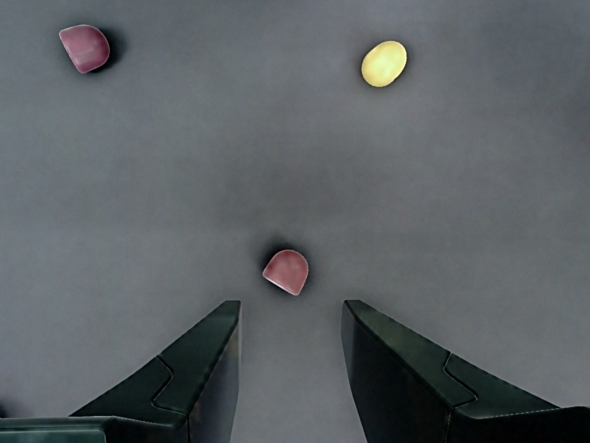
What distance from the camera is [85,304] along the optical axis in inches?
5.43

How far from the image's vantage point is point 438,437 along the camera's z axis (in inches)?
2.44

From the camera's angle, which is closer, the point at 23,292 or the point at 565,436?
the point at 565,436

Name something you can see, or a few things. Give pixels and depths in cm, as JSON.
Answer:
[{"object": "yellow candy", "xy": [380, 57], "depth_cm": 13.6}, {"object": "red candy", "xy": [293, 273], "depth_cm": 13.1}]

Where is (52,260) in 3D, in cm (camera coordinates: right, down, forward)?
(-7.7, 1.3, 13.8)

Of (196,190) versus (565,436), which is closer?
(565,436)

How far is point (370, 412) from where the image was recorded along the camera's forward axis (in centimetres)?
8.8

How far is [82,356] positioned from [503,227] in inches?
5.69

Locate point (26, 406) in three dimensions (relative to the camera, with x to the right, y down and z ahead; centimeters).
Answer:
(-8.4, 5.8, 13.6)

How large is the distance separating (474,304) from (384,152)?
59 millimetres

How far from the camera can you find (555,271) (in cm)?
15.0

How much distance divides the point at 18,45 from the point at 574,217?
7.62 inches

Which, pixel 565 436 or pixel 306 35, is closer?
pixel 565 436

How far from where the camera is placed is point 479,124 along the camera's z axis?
0.150 meters

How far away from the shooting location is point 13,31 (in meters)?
0.139

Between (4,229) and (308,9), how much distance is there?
0.400 ft

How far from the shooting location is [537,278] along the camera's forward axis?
0.492 ft

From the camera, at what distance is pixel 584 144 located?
0.501 ft
